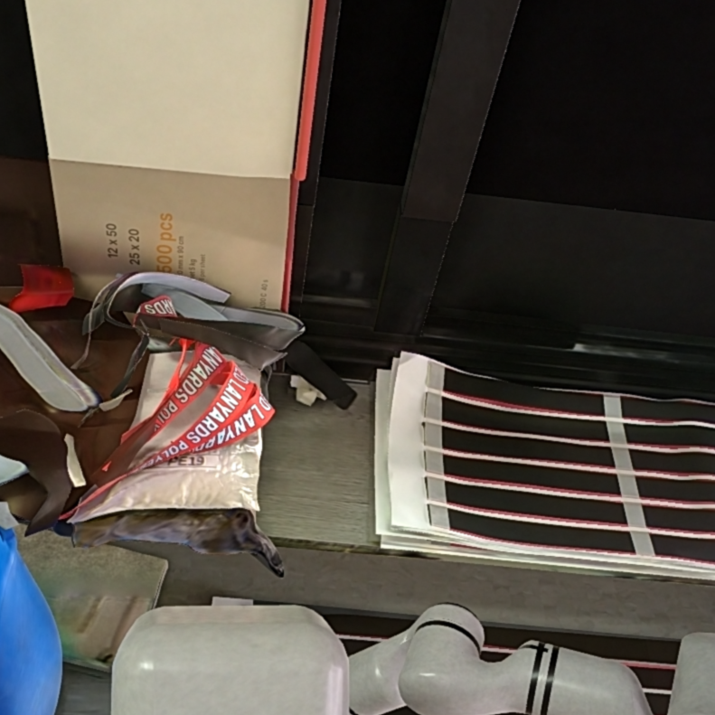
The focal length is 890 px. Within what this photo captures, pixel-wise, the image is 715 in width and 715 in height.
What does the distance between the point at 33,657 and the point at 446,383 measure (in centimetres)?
49.1

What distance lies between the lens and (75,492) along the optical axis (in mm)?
723

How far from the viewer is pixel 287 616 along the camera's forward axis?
44.7 cm

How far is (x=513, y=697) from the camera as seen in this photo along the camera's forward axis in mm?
691

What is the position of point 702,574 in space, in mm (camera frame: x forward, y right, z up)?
(868, 333, -211)

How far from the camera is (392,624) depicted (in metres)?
1.090

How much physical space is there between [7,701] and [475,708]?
381 millimetres

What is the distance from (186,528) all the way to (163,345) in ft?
0.696

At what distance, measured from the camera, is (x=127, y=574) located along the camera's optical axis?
1.067 m

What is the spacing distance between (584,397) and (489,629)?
331mm

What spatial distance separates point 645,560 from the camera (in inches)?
33.43

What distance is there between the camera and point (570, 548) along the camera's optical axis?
84.6cm

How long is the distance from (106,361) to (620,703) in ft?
1.716

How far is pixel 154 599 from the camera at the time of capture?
3.449 feet

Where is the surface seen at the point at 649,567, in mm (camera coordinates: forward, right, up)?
(865, 281, -203)

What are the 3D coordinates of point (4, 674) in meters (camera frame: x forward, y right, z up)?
(0.684, -0.282, -0.254)

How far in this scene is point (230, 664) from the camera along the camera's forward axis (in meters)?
0.407
